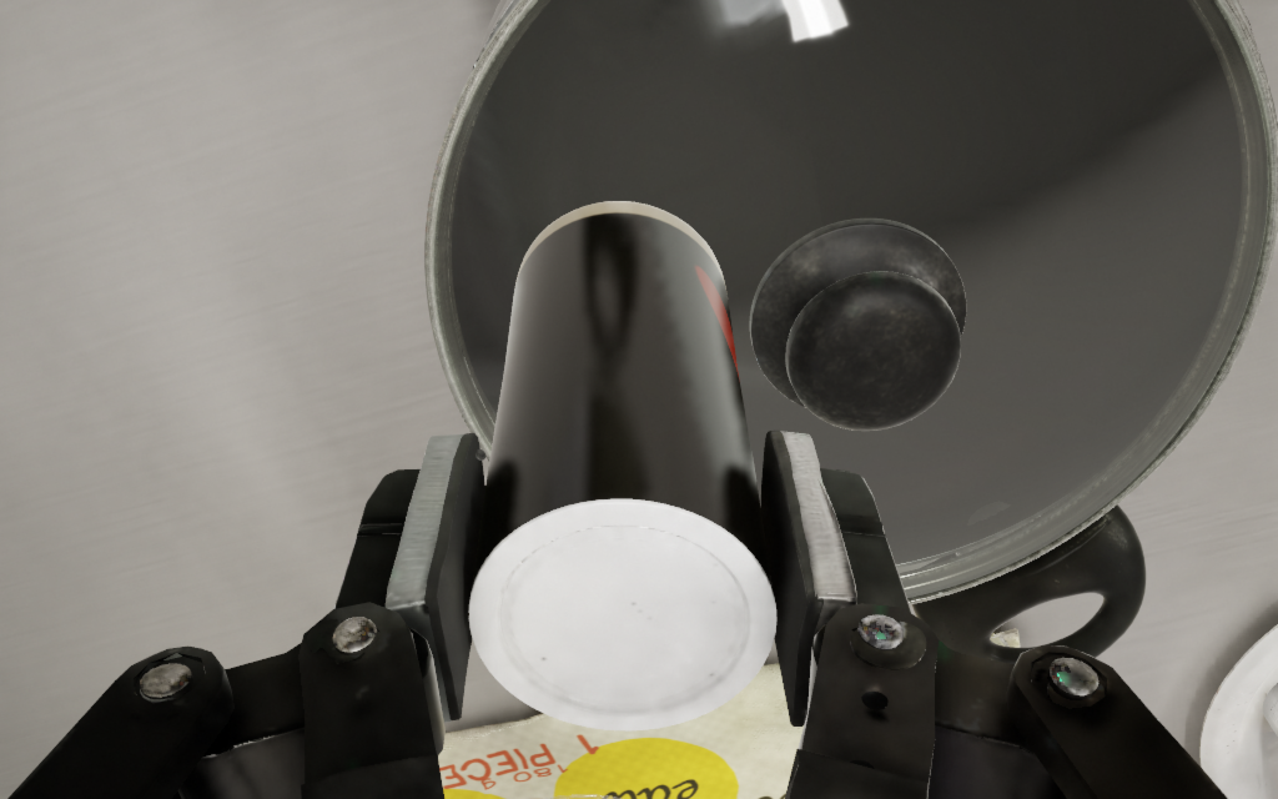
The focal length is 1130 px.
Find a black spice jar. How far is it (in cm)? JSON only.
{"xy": [614, 395], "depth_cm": 15.5}
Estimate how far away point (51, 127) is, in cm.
41.1
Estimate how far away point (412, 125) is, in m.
0.413
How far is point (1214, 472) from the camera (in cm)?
50.5
